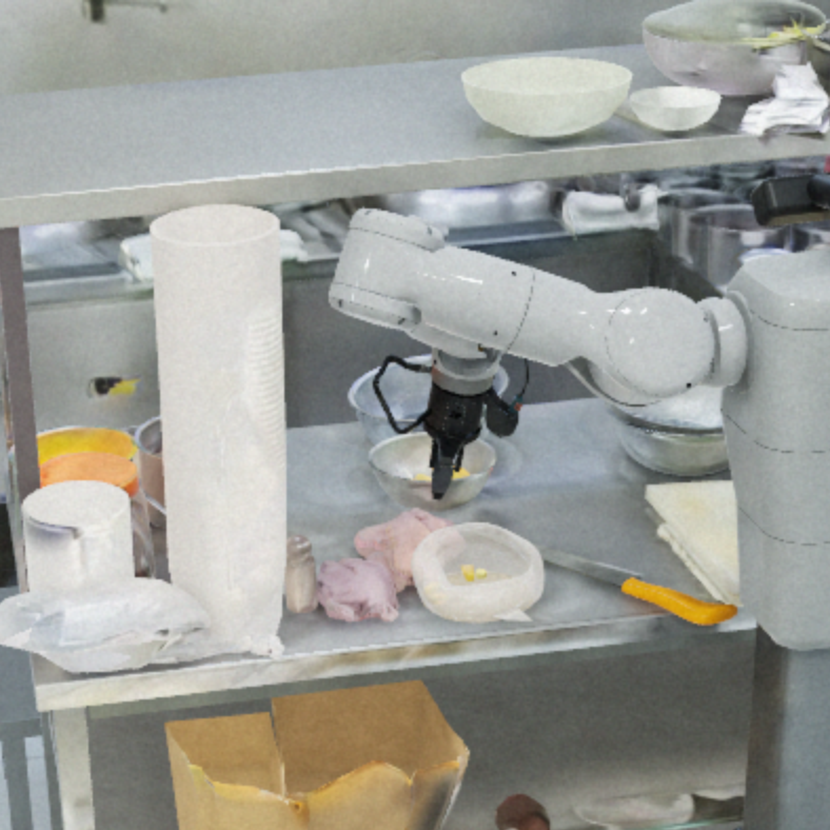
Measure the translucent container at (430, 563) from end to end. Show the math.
Real size ~ 16.0 cm
Edges: (412, 572), (542, 572)
Apparent size = 542 - 412 = 130 px
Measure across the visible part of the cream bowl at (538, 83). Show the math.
Real size ~ 18.7 cm
Edges: (467, 96), (625, 96)
Apparent size = 625 - 467 = 158 px
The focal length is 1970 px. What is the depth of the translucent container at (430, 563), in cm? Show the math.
Depth = focal length * real size / apparent size = 1970 * 16.0 / 130 = 242.5 cm
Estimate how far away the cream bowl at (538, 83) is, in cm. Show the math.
Depth = focal length * real size / apparent size = 1970 * 18.7 / 158 = 233.2 cm
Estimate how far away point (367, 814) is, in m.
2.391
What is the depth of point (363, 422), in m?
2.865
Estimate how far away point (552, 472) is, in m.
2.810
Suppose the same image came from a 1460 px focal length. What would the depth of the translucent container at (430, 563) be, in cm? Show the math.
Depth = focal length * real size / apparent size = 1460 * 16.0 / 130 = 179.7 cm
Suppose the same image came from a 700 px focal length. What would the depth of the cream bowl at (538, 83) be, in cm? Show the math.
Depth = focal length * real size / apparent size = 700 * 18.7 / 158 = 82.8 cm
